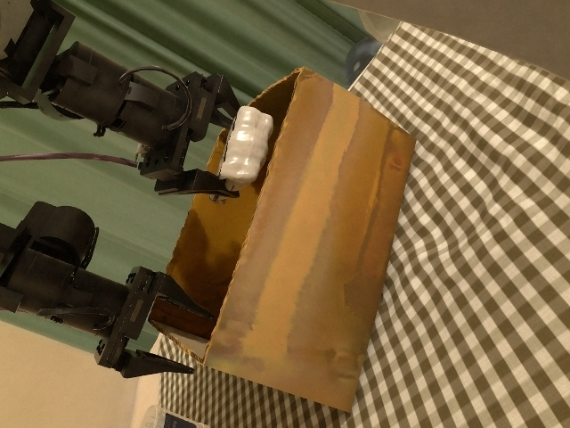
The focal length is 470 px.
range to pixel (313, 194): 42.7 centimetres
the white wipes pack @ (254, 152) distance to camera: 45.3 centimetres
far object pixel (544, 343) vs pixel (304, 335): Pixel (304, 335)
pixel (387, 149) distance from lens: 49.2 centimetres
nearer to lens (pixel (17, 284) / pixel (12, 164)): Pixel (17, 284)
